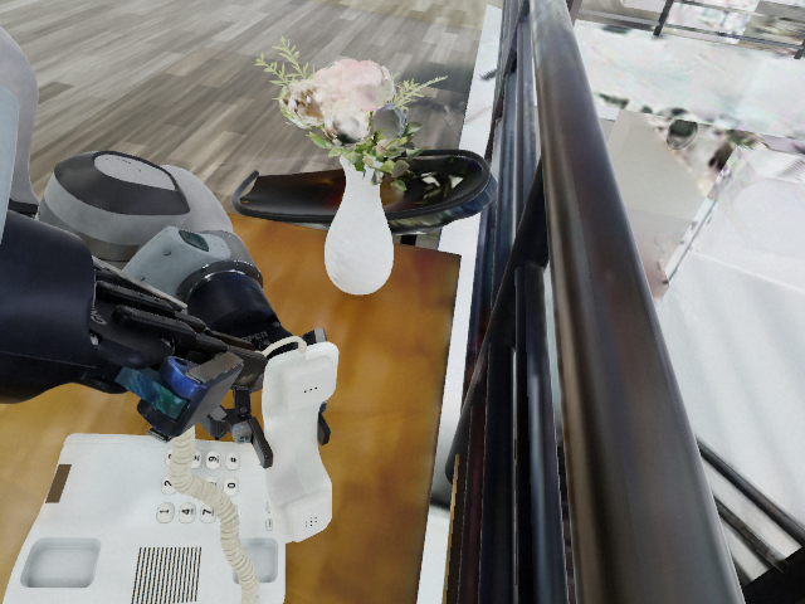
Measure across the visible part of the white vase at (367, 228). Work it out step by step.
Physical size ≈ 8.2 cm
Endpoints: (332, 222), (389, 232)
Apparent size = √((389 - 332)² + (232 - 222)²) = 58 px
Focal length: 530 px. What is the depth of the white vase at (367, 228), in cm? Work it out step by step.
Depth = focal length × physical size / apparent size = 530 × 8.2 / 58 = 74.9 cm
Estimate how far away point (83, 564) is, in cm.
44.1
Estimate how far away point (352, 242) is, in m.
0.735
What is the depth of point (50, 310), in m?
0.194
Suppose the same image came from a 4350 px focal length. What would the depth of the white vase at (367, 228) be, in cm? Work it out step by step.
Depth = focal length × physical size / apparent size = 4350 × 8.2 / 58 = 615.0 cm
